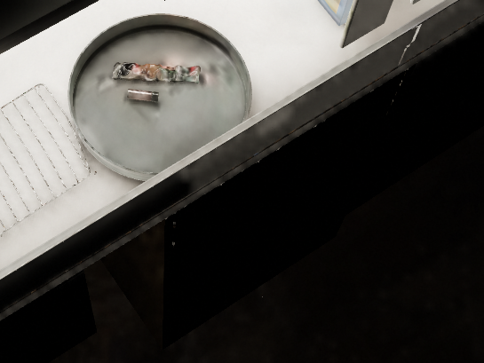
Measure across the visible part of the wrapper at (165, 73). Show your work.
Real span ≈ 12.4 cm
Edge pixels: (112, 70), (198, 75)
Span in the image = sqrt((198 - 112)^2 + (75 - 70)^2) = 86 px
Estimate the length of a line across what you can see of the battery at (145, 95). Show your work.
Real span ≈ 4.5 cm
Edge pixels: (127, 93), (158, 97)
Span in the image = sqrt((158 - 127)^2 + (97 - 93)^2) = 31 px
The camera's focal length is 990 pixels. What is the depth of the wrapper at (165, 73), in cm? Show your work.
Distance from the camera = focal length * real span / span in the image = 990 * 12.4 / 86 = 142.7 cm
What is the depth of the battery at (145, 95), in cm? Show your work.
Distance from the camera = focal length * real span / span in the image = 990 * 4.5 / 31 = 143.7 cm
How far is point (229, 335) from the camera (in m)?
2.177
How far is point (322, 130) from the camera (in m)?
1.474
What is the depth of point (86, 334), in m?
1.983
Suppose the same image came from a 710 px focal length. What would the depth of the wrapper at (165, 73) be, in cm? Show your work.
Distance from the camera = focal length * real span / span in the image = 710 * 12.4 / 86 = 102.4 cm
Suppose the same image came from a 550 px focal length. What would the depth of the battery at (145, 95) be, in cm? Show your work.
Distance from the camera = focal length * real span / span in the image = 550 * 4.5 / 31 = 79.8 cm
